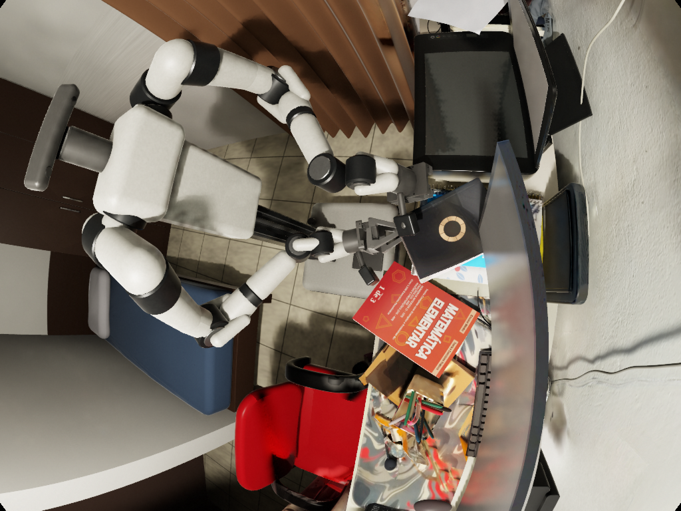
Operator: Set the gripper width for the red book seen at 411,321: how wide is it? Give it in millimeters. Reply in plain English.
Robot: Width-wise, the red book seen at 411,321 comes in at 176 mm.
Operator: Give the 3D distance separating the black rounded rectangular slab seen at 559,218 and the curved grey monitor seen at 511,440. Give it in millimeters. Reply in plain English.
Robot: The 3D distance between the black rounded rectangular slab seen at 559,218 and the curved grey monitor seen at 511,440 comes to 437 mm.
